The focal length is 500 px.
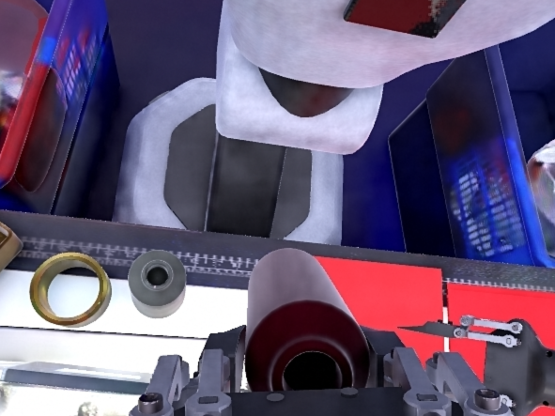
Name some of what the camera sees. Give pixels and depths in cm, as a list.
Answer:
- gold hollow cylinder (95, 312): 52.5 cm
- grey hollow cylinder (165, 293): 46.1 cm

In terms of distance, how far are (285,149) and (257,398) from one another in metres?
0.81

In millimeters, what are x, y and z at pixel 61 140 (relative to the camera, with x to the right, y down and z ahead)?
(-418, -131, 971)

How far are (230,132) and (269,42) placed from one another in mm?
171

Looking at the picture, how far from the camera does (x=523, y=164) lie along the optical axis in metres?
0.92

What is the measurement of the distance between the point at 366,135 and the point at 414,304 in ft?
0.79

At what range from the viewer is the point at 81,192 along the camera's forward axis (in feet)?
3.88

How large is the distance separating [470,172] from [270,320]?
100.3 cm

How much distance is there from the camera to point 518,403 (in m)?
0.43

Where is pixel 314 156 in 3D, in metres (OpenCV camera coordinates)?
(0.082, -0.116, 1.126)

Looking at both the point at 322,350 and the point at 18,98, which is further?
the point at 18,98

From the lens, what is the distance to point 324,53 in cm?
37.8

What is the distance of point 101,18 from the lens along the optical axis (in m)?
1.08

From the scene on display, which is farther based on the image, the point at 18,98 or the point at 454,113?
the point at 454,113

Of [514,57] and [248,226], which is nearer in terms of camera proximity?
[248,226]

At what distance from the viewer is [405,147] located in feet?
4.58

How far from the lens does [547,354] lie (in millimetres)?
438

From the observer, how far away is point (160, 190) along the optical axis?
103.1cm
